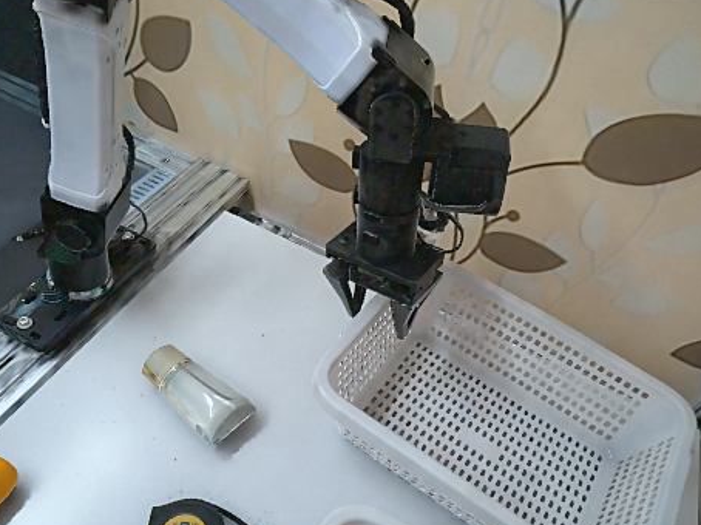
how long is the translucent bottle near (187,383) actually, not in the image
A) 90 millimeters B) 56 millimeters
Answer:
A)
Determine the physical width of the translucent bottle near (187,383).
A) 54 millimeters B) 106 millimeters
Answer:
A)
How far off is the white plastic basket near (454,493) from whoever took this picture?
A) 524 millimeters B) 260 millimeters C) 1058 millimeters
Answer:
A)
